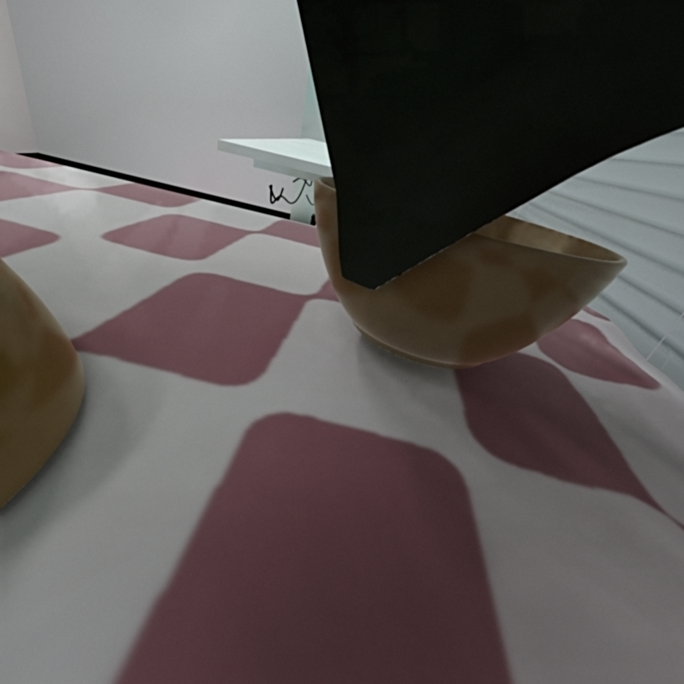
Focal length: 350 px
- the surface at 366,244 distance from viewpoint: 4 inches.
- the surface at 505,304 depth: 4 inches.
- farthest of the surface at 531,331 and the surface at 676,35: The surface at 531,331.
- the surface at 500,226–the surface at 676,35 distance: 6 inches.
